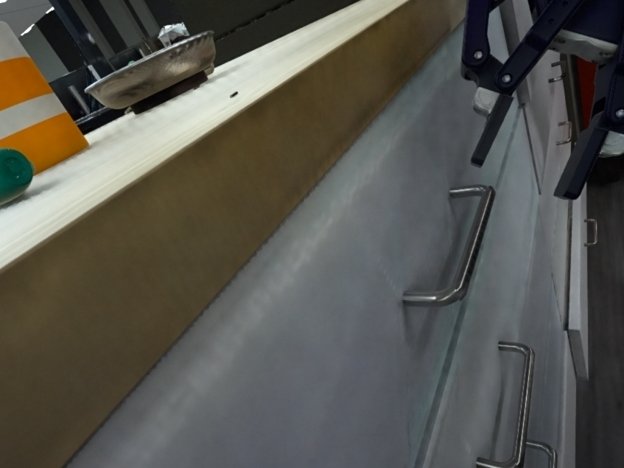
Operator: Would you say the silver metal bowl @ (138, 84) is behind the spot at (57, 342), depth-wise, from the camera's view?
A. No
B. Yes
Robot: B.
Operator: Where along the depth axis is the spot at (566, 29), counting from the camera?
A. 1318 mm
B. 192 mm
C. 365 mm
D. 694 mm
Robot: B.
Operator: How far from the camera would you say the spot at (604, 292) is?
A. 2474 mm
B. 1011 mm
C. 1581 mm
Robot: B.
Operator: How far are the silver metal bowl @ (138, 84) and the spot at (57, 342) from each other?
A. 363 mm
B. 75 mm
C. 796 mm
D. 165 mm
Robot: A.
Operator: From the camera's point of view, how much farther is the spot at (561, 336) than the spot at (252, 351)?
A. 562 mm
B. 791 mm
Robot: A.
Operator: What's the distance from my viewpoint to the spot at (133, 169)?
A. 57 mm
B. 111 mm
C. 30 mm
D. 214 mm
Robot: B.
